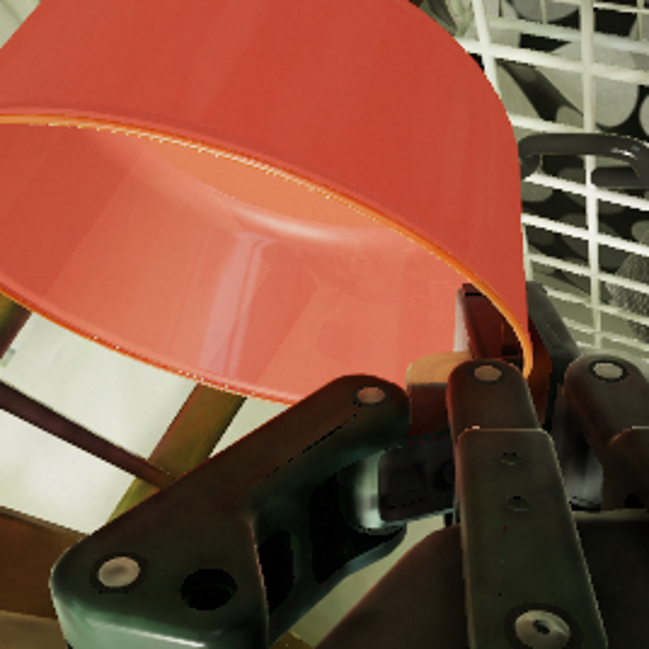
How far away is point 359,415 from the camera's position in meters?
0.114

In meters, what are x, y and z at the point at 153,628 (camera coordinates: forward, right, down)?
(0.079, -0.017, 0.031)

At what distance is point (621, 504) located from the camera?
101mm

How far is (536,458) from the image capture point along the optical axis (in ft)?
0.312

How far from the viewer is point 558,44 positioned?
0.731 m

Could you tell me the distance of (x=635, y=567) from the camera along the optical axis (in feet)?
0.286

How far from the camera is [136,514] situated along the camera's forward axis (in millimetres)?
94

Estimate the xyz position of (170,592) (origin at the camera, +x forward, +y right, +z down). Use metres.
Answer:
(0.083, -0.016, 0.028)

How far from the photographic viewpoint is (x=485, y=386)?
120mm

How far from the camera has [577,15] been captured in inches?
27.91
